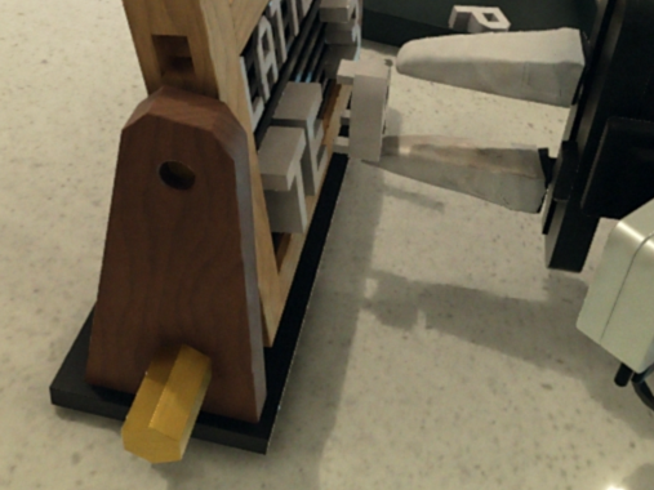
How long is the rod at pixel (x=182, y=374) at its longest point?
The estimate for the length of the rod at pixel (x=182, y=374) is 0.034 metres.
Width across the rod at pixel (x=182, y=374), please.
The rod at pixel (x=182, y=374) is roughly 0.018 metres across.
What's the 3D distance the rod at pixel (x=182, y=374) to the letter at pixel (x=363, y=132)?
The 3D distance between the rod at pixel (x=182, y=374) and the letter at pixel (x=363, y=132) comes to 0.105 metres.
Who's closer to the camera, the rod at pixel (x=182, y=374) or the letter at pixel (x=363, y=132)?
Between the rod at pixel (x=182, y=374) and the letter at pixel (x=363, y=132), the one more in the foreground is the rod.
